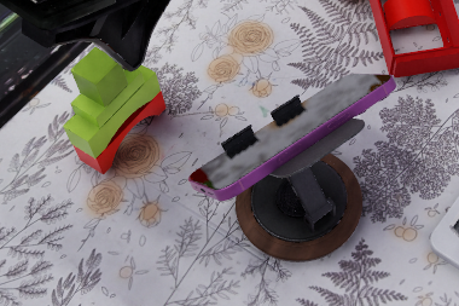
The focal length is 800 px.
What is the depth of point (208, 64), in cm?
69.1
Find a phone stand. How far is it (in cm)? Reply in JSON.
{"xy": [321, 209], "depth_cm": 57.6}
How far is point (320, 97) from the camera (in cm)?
58.0
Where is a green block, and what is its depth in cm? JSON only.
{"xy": [83, 132], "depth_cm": 58.9}
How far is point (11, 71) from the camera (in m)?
0.687
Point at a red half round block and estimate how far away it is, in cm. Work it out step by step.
Location: (408, 4)
Opposite edges: (385, 12), (431, 6)
Size in the image = √((431 - 385)² + (12 - 6)²) = 46 px
Real size ≈ 4.0 cm
Depth = focal length · real size / size in the image = 800 · 4.0 / 46 = 69.6 cm
